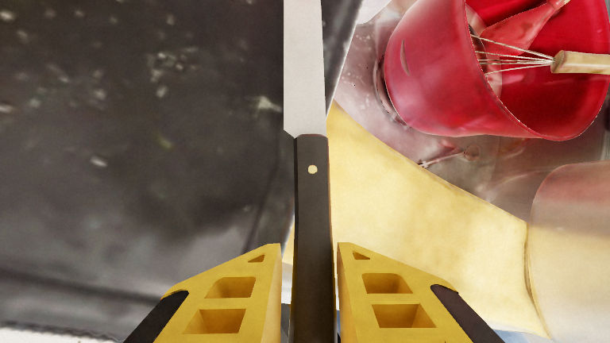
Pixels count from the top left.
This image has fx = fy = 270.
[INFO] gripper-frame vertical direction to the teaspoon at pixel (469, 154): down
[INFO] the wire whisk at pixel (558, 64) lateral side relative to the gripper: right
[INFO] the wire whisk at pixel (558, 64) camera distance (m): 0.277
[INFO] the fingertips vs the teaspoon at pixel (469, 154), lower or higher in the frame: lower
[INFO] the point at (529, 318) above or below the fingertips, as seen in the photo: below
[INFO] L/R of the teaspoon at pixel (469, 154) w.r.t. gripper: right
